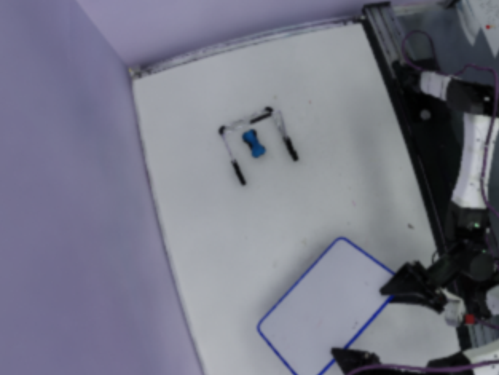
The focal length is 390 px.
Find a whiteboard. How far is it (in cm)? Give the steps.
Pixel: (314, 323)
Opposite edges: (280, 359), (374, 258)
Apparent size = √((374 − 280)² + (359 − 258)²) = 138 px
Physical size ≈ 30.0 cm
Distance = focal length × physical size / apparent size = 390 × 30.0 / 138 = 84.8 cm
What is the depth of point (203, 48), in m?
1.072
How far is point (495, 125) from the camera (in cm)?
64.4
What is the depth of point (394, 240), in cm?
102.7
